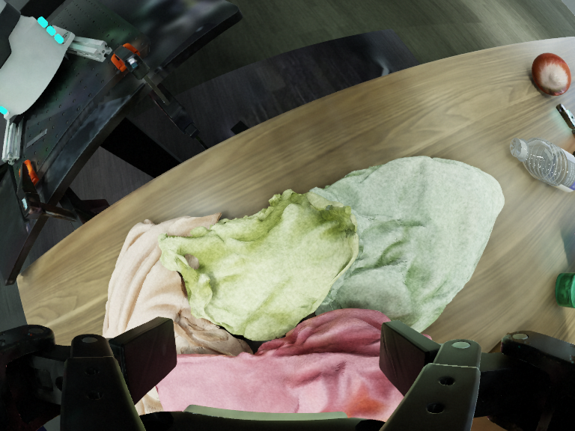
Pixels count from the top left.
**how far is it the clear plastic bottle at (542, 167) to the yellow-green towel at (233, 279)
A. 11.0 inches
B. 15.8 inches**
B. 15.8 inches

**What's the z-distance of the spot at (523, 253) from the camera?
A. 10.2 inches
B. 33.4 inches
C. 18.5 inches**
A. 10.2 inches

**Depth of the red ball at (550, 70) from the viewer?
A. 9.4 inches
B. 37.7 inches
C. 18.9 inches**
A. 9.4 inches

